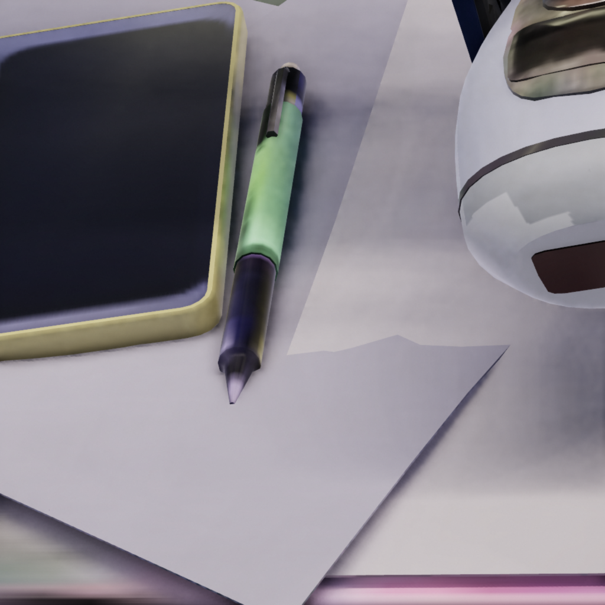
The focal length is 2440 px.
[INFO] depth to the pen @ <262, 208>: 607 millimetres
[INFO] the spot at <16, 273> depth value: 605 millimetres
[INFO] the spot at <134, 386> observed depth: 565 millimetres
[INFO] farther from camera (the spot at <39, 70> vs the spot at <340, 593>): the spot at <39, 70>
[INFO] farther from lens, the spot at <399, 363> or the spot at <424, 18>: the spot at <424, 18>
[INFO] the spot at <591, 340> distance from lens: 549 millimetres
